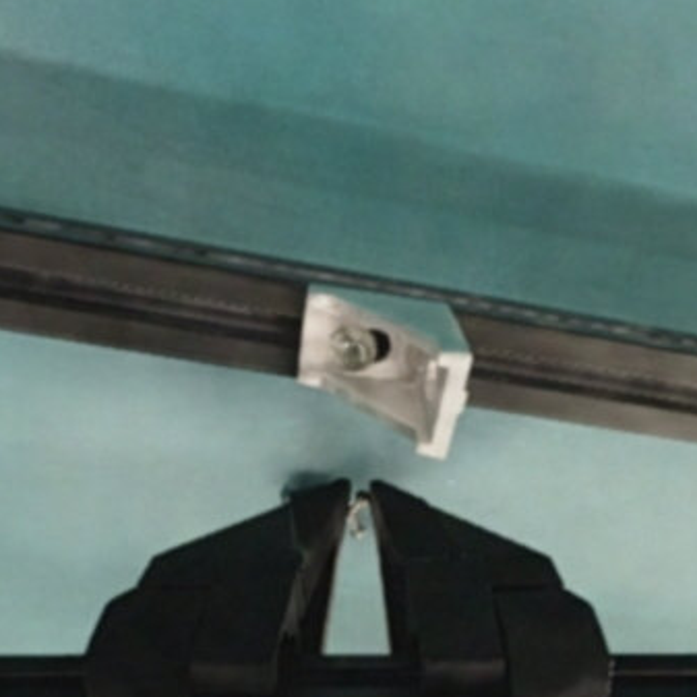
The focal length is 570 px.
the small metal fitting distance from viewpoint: 105 mm
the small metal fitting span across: 23 mm
